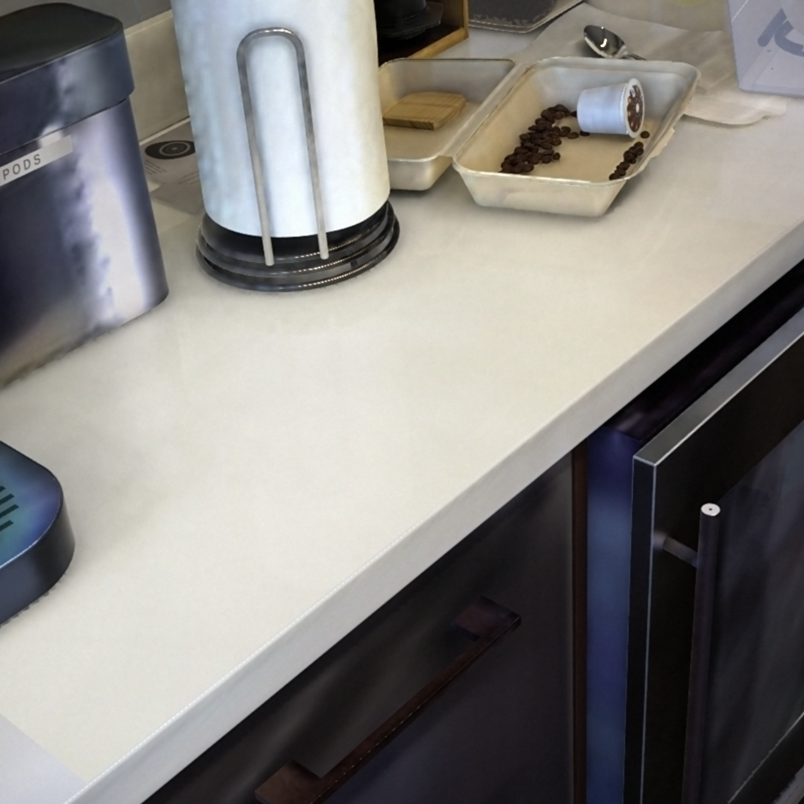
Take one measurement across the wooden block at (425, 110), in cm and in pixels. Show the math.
Physical span ≈ 6.7 cm
Endpoints: (389, 107), (459, 113)
Apparent span = √((459 - 389)² + (113 - 107)²) = 70 px
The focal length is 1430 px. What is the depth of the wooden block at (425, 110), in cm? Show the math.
Distance from the camera = focal length · physical span / apparent span = 1430 · 6.7 / 70 = 136.9 cm
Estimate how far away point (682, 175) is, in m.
1.186
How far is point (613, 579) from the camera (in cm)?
107.2
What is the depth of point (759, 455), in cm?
108.7
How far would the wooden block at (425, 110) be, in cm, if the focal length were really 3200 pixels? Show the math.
Distance from the camera = focal length · physical span / apparent span = 3200 · 6.7 / 70 = 306.3 cm
